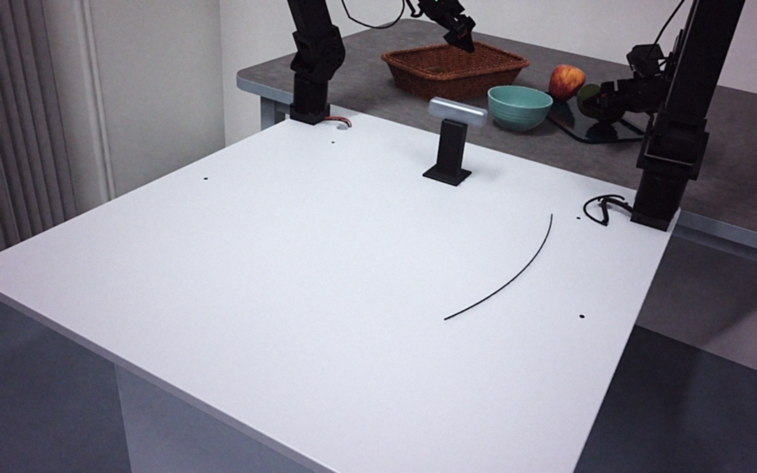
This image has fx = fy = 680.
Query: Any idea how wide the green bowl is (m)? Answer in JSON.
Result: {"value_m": 0.11}
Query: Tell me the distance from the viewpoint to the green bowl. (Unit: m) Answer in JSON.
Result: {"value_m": 1.22}
